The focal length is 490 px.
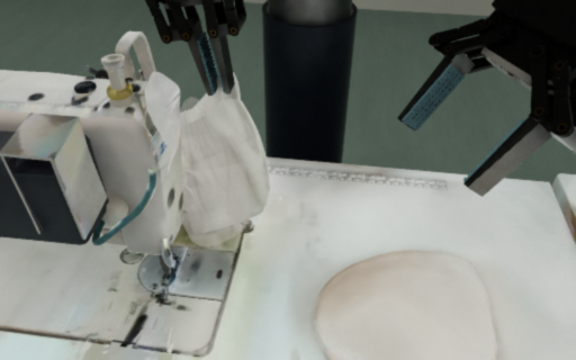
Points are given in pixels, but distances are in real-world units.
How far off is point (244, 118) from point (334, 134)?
0.384 metres

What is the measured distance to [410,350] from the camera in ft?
1.369

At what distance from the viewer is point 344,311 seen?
454 mm

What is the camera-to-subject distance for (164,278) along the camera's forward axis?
513 millimetres

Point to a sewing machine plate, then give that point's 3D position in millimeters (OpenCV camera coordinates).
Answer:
[204,275], at (-90, 102, 521)

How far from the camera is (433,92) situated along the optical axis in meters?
0.409

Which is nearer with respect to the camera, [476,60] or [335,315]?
[476,60]

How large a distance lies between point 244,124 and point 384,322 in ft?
0.837

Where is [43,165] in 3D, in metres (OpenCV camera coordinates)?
(-0.168, -0.010, 0.334)

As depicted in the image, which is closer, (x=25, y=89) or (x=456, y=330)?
(x=25, y=89)

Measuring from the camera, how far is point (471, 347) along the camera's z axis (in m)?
0.439

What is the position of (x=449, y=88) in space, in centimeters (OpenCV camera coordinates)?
(13.7, -7.8, 41.3)

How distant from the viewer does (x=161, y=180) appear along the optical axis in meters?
0.402

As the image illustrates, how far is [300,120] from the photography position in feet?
2.804

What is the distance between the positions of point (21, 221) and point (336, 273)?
0.983 ft

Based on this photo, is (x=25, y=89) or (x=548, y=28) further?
(x=25, y=89)

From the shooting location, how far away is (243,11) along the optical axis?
474mm

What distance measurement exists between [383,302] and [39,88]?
0.350 meters
